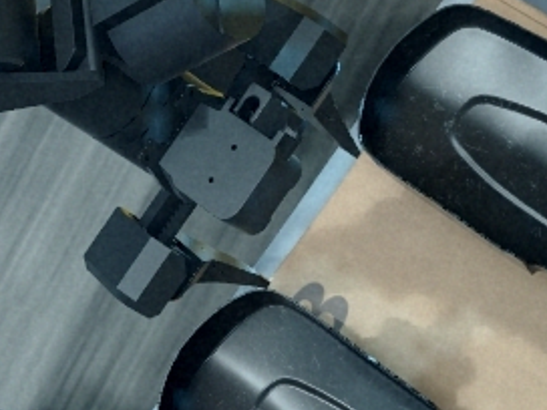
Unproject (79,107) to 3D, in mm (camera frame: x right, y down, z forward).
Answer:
(-97, -49, 859)

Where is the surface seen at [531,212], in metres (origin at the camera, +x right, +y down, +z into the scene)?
(0.177, 0.005, 1.192)

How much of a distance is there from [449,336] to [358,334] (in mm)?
64

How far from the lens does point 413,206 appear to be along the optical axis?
122.2cm

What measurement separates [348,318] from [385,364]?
0.043 metres

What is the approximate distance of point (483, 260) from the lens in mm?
1198

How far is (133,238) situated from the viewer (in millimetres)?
922

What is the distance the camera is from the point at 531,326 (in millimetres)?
1177

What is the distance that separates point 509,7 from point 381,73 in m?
0.107

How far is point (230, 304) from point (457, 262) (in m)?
0.160

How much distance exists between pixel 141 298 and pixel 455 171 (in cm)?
36.7

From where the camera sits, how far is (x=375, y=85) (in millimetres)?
1215

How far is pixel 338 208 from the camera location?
1237mm

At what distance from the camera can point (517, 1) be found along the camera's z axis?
1.240 metres

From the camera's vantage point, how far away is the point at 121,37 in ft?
2.695

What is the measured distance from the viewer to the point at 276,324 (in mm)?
1216

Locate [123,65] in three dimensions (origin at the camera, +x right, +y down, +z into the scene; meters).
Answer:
(-0.073, -0.068, 0.829)
